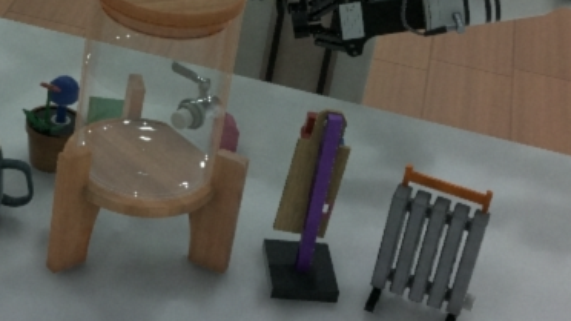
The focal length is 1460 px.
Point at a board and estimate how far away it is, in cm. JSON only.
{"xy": [304, 149], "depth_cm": 147.0}
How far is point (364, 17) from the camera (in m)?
1.64
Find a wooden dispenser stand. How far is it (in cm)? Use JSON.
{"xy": [218, 194], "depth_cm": 148.6}
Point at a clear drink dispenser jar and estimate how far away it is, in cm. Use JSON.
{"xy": [151, 155], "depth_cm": 142.1}
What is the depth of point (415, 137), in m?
1.81
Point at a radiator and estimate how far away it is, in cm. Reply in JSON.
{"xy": [453, 234], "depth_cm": 144.9}
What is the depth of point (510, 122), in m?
3.33
